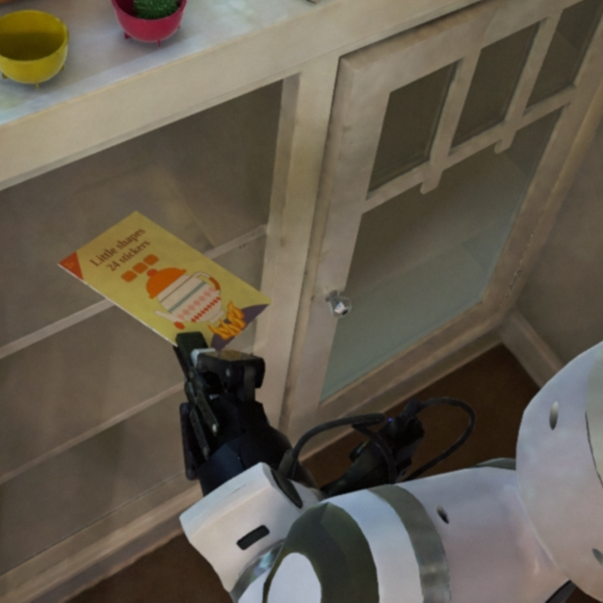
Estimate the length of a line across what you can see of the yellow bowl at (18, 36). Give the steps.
True size ≈ 5.9 cm
Opposite edges: (20, 82), (31, 9)
Apparent size = √((31 - 20)² + (82 - 9)²) = 74 px
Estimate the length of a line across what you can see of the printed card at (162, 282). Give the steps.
True size ≈ 14.6 cm
Opposite edges: (95, 238), (239, 333)
Apparent size = √((239 - 95)² + (333 - 238)²) = 173 px
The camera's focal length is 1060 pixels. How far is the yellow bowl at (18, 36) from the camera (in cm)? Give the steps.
Distance = focal length · true size / apparent size = 1060 · 5.9 / 74 = 84.5 cm
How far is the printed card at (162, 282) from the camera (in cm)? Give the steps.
Distance = focal length · true size / apparent size = 1060 · 14.6 / 173 = 89.5 cm
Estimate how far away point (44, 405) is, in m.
1.382
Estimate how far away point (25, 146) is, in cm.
82.4
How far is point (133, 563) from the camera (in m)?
1.662
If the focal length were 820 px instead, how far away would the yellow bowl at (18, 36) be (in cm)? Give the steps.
Distance = focal length · true size / apparent size = 820 · 5.9 / 74 = 65.4 cm
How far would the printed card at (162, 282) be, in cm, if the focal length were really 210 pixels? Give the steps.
Distance = focal length · true size / apparent size = 210 · 14.6 / 173 = 17.7 cm
